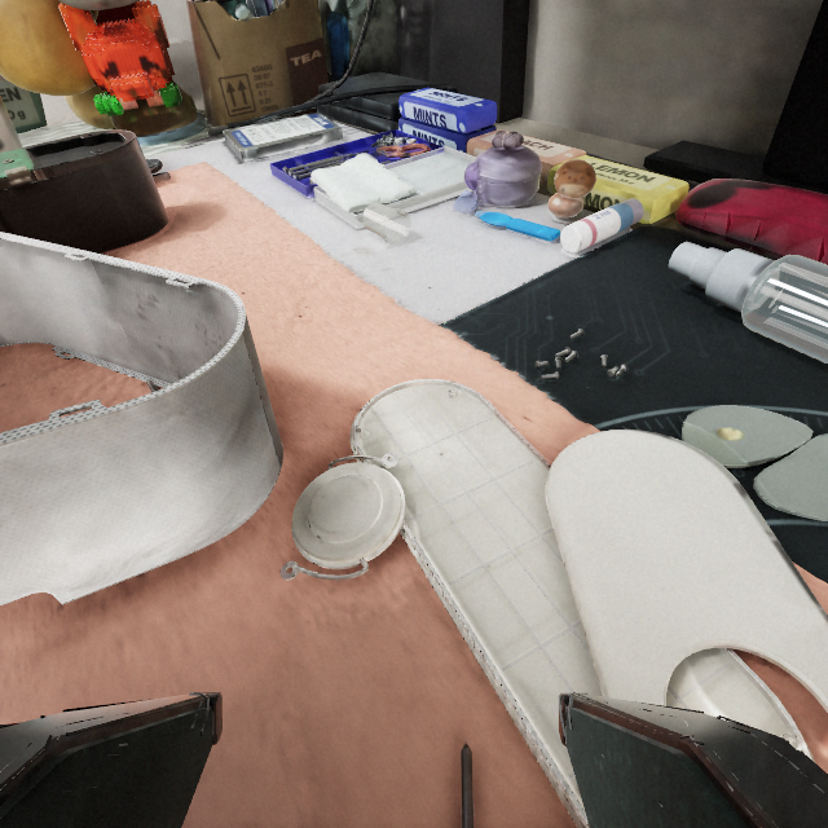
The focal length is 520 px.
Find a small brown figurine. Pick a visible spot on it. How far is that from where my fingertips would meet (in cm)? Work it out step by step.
Where the fingertips would meet: at (390, 712), depth ≈ 6.5 cm
Small brown figurine: at (560, 205), depth ≈ 31.3 cm
Ahead = object depth - fingertip depth = 31.3 - 6.5 = 24.8 cm
Right of the fingertips ≈ 9.1 cm
Down from the fingertips ≈ -16.3 cm
Total distance = √(ahead² + right² + down²) = √(24.8² + 9.1² + (-16.3)²) = 31.0 cm
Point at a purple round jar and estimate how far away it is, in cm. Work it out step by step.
Pixel: (492, 172)
Opposite edges: (475, 160), (524, 203)
Span in pixels = √((524 - 475)² + (203 - 160)²) = 65 px
Actual span ≈ 4.2 cm
Distance = focal length × actual span / span in pixels = 520 × 4.2 / 65 = 33.6 cm
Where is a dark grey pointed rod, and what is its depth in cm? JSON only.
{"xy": [465, 797], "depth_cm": 11.1}
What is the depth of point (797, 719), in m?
0.120
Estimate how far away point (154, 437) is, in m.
0.130
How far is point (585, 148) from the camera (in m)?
0.426
